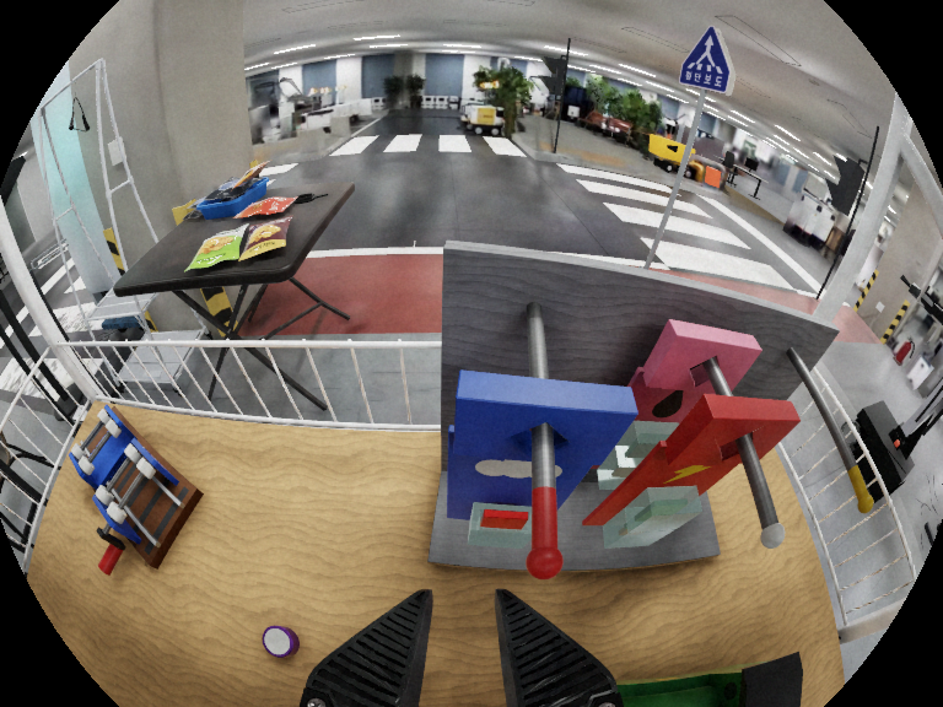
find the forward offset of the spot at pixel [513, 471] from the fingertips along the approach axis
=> 0.5 inches
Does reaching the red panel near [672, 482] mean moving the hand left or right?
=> Right
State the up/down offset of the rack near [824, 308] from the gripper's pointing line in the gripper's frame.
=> Up by 3.8 inches
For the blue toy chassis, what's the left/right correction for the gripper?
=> Left by 10.4 inches
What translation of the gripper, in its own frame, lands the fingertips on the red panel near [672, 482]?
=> Right by 3.0 inches / up by 1.4 inches / forward by 0.6 inches
